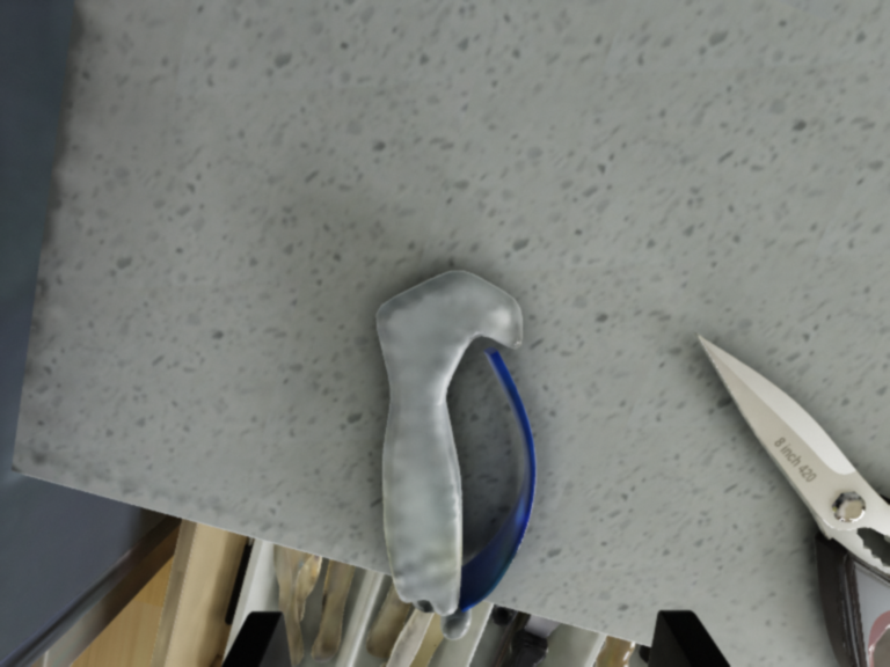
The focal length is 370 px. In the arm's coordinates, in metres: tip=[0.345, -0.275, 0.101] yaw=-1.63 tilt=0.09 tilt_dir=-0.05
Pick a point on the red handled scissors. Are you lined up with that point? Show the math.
Red handled scissors: pixel (821, 462)
Spot straight below the gripper: (460, 482)
Gap right in the picture ≈ 0.139 m
Gap up in the picture ≈ 0.009 m
Picture right, in the arm's axes = (cos(yaw), sin(yaw)) = (cos(-1.63), sin(-1.63)) = (-0.059, -0.998)
Picture up, in the arm's axes = (-sin(yaw), cos(yaw)) = (0.998, -0.059)
Move = gap right × picture right + gap up × picture up = 0.139 × (-0.059, -0.998) + 0.009 × (0.998, -0.059) = (0.001, -0.139) m
Target = tip + move = (0.345, -0.275) + (0.001, -0.139) = (0.346, -0.414) m
Distance to move = √(0.001² + (-0.139)²) = 0.139 m
Lined up (within 0.02 m)? 0.139 ≥ 0.02, so no
